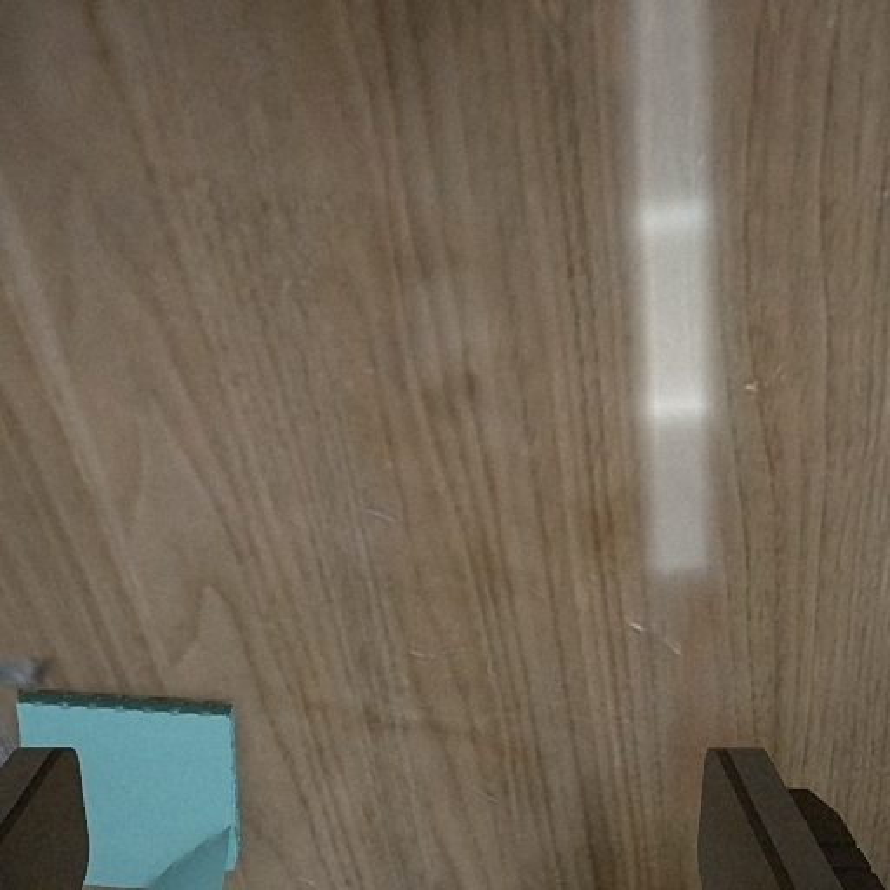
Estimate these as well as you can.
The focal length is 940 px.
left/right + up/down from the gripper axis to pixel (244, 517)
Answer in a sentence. To line the gripper up with pixel (244, 517) in its own frame, it should move 58 millimetres left and 23 millimetres down.
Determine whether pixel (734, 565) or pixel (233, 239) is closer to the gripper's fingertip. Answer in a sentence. I'd say pixel (233, 239).
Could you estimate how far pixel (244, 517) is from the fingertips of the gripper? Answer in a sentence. The fingertips are 180 millimetres from pixel (244, 517).
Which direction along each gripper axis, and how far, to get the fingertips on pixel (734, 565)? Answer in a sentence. Move 103 millimetres right, 40 millimetres down and 170 millimetres forward.
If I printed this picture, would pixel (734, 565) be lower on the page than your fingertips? No.
